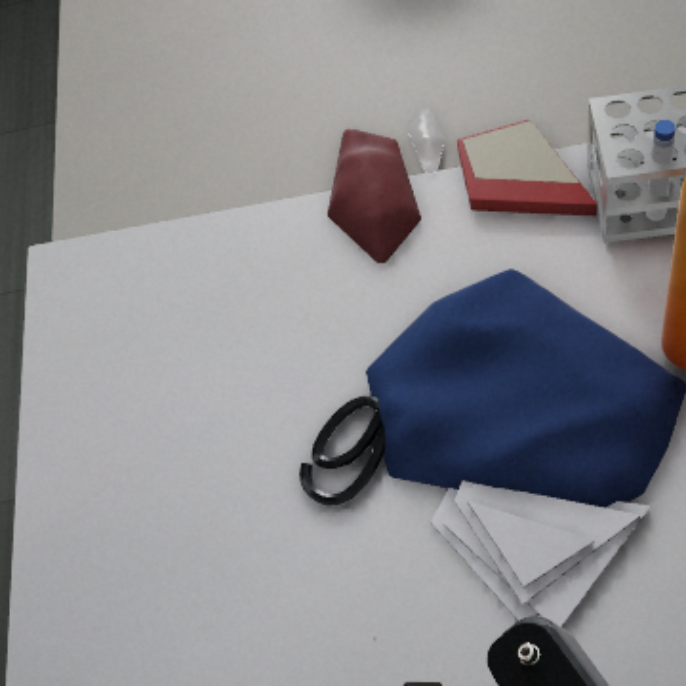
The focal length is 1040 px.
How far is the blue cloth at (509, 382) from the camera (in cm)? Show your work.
Real size ≈ 23.1 cm
Edges: (369, 364), (681, 404)
Size in pixels = √((681 − 369)² + (404 − 364)²) = 315 px
Depth = focal length × real size / size in pixels = 1040 × 23.1 / 315 = 76.3 cm
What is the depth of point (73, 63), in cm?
106.8
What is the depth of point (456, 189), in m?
0.897
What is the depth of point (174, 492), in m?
0.768
